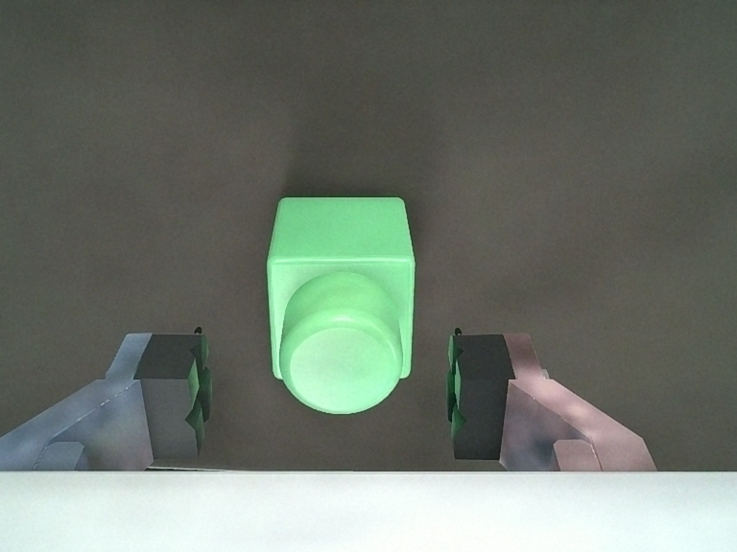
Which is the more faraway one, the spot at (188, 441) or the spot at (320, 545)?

the spot at (188, 441)

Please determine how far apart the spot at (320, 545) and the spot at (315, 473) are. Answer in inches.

~0.5in

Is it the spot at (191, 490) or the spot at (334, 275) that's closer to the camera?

the spot at (191, 490)

